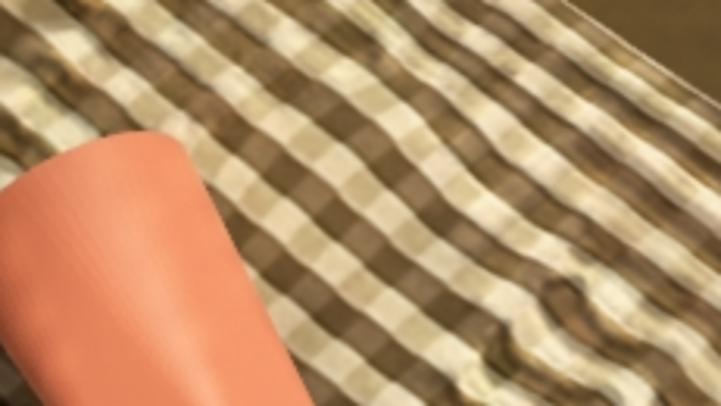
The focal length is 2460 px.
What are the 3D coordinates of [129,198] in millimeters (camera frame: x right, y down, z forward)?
(-55, -1, 592)

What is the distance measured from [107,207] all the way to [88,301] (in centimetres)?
2.3

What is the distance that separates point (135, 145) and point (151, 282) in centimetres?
3.9

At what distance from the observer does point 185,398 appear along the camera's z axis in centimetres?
57.2

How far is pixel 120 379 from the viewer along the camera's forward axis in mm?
578

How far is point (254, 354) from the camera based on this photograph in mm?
587

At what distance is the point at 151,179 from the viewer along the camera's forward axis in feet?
1.963

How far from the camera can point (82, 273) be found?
584mm

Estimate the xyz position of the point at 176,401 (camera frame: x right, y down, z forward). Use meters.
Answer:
(-0.042, 0.046, 0.572)

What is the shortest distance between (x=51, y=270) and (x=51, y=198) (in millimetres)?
17

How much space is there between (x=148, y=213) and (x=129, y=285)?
20 mm

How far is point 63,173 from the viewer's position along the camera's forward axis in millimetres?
592

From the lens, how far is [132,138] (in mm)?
602

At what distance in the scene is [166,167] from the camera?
0.605 m
